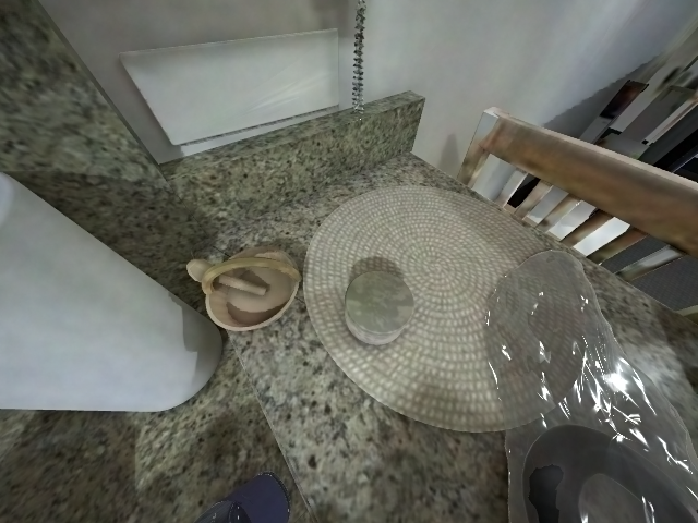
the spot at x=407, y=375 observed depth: 9.1 inches
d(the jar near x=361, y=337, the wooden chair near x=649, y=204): 14.9 inches
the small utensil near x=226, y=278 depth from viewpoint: 10.1 inches
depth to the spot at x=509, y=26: 19.3 inches
